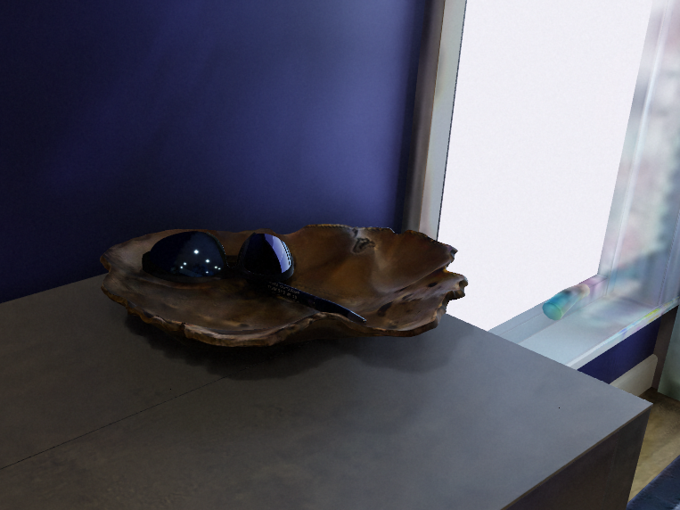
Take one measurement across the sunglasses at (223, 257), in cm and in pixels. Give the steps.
True size: about 13.4 cm
Opposite edges: (142, 257), (292, 257)
Size in the image = 292 - 142 = 150 px
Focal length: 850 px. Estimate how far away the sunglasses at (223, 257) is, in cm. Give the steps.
Distance = focal length * true size / size in the image = 850 * 13.4 / 150 = 75.9 cm
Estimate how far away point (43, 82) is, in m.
0.762
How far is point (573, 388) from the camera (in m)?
0.649
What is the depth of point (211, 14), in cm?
86.4
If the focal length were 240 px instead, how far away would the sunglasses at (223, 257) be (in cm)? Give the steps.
Distance = focal length * true size / size in the image = 240 * 13.4 / 150 = 21.4 cm
